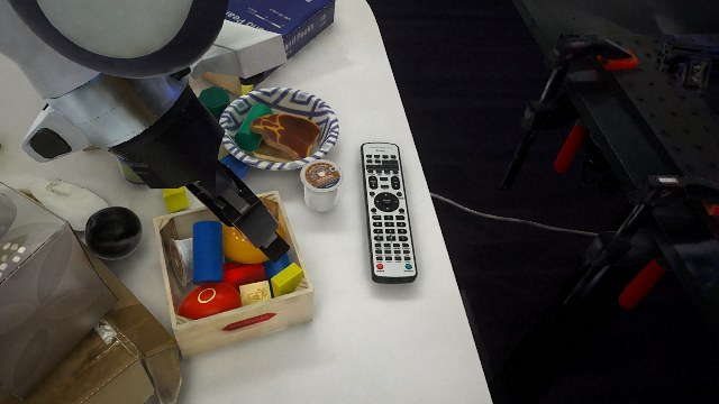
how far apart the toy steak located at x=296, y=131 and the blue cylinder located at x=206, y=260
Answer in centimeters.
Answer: 23.4 centimeters
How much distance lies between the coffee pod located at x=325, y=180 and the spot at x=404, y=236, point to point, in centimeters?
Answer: 11.2 centimeters
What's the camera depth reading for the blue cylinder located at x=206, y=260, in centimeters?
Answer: 54.7 centimeters
